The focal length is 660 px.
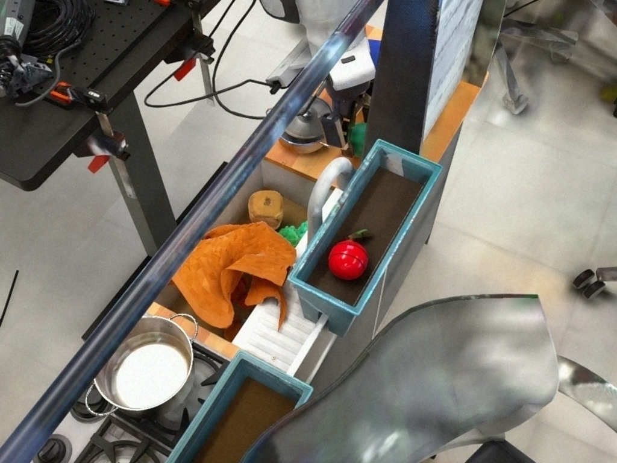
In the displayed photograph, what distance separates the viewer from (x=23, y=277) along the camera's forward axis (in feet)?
5.529

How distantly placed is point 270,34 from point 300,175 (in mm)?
1181

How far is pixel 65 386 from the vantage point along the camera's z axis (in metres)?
0.412

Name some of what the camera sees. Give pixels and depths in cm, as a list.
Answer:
- teal planter box (408,179): 95.8 cm
- orange towel (220,250): 101.2 cm
- yellow-brown toy food (268,210): 114.2 cm
- shiny red ball (350,266): 84.6 cm
- office chair (596,289): 161.0 cm
- silver pot (153,391): 89.6 cm

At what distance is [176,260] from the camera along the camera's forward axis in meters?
0.466

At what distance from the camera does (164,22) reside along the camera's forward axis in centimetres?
115.6

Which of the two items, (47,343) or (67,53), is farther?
(47,343)

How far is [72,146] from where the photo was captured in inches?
40.29

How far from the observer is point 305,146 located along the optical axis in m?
1.143

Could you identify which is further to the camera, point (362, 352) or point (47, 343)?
point (47, 343)

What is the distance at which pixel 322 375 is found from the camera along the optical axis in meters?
1.113

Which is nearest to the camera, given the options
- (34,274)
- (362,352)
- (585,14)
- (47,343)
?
(362,352)

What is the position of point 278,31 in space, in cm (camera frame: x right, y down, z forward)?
(-10.1, -66.2, 219.7)

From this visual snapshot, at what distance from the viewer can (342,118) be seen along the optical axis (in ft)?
3.436

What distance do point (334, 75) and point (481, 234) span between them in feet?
3.090

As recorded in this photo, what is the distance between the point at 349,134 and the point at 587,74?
1338 mm

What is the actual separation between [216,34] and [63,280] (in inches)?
38.38

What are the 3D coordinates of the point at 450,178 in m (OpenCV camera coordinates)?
(0.398, -0.149, 1.864)
